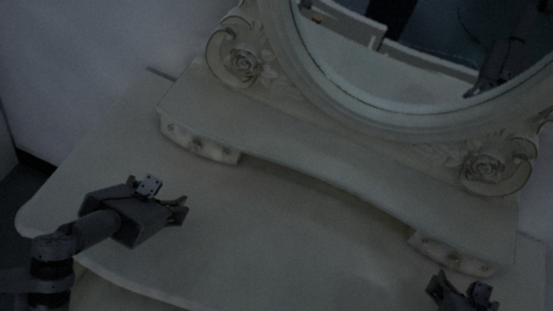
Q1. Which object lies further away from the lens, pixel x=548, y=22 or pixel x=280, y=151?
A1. Pixel x=280, y=151 is further away.

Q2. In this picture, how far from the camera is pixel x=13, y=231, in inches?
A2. About 64.8 inches.

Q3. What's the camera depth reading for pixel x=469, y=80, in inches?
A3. 34.1 inches or so.

